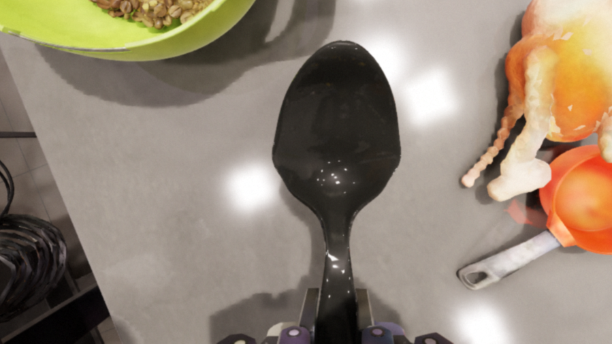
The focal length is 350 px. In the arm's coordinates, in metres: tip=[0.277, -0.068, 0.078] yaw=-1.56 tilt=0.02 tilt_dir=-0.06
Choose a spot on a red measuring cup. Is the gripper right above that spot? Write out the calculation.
Red measuring cup: pixel (576, 191)
Where the gripper would land: (338, 249)
Error right in the picture ≈ 0.177 m
Error up in the picture ≈ 0.046 m
Picture right, in the arm's axes = (cos(yaw), sin(yaw)) = (cos(-1.56), sin(-1.56)) = (0.011, -1.000)
Picture up, in the arm's axes = (-sin(yaw), cos(yaw)) = (1.000, 0.011)
Move = error right × picture right + error up × picture up = 0.177 × (0.011, -1.000) + 0.046 × (1.000, 0.011) = (0.048, -0.176) m
Target = tip + move = (0.277, -0.068) + (0.048, -0.176) = (0.325, -0.244) m
Distance to move = √(0.048² + (-0.176)²) = 0.182 m
Lined up (within 0.02 m)? 0.182 ≥ 0.02, so no
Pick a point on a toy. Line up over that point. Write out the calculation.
Toy: pixel (587, 51)
Where the gripper would land: (338, 249)
Error right in the picture ≈ 0.154 m
Error up in the picture ≈ 0.139 m
Picture right, in the arm's axes = (cos(yaw), sin(yaw)) = (cos(-1.56), sin(-1.56)) = (0.011, -1.000)
Picture up, in the arm's axes = (-sin(yaw), cos(yaw)) = (1.000, 0.011)
Move = error right × picture right + error up × picture up = 0.154 × (0.011, -1.000) + 0.139 × (1.000, 0.011) = (0.141, -0.152) m
Target = tip + move = (0.277, -0.068) + (0.141, -0.152) = (0.418, -0.220) m
Distance to move = √(0.141² + (-0.152)²) = 0.207 m
Lined up before moving (within 0.02 m)? 0.207 ≥ 0.02, so no
